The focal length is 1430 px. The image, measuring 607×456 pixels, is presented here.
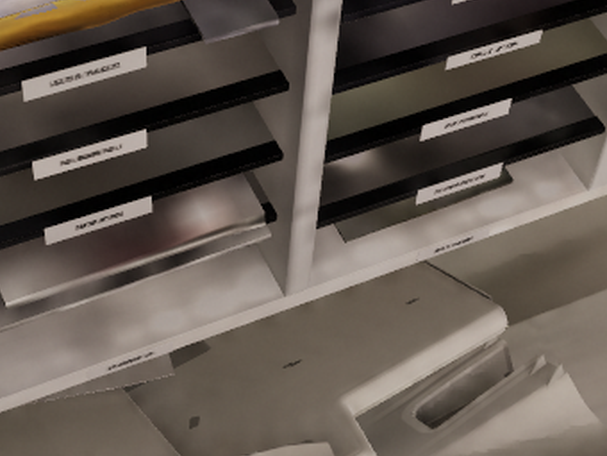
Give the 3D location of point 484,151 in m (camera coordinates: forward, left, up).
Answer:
(0.987, -0.126, 0.053)

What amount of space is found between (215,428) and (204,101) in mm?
322

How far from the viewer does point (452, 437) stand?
1.110 m

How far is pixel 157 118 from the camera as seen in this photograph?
0.812 meters

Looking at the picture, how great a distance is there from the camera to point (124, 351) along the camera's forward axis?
3.116 ft

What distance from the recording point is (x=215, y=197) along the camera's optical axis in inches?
35.67

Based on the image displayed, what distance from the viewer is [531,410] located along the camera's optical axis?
110.3 cm

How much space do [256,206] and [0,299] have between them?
165 millimetres

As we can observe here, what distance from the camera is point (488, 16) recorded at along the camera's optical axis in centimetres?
88.2

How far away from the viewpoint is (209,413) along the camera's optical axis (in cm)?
108.2

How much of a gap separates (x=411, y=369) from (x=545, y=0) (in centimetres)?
30.1

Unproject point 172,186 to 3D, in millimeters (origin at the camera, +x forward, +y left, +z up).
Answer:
(865, 79, 25)

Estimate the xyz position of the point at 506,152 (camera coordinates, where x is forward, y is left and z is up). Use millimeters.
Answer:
(985, -140, 52)

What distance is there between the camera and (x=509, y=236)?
5.697ft

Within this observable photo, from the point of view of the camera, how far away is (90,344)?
3.122 feet

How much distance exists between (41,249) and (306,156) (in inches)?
6.68
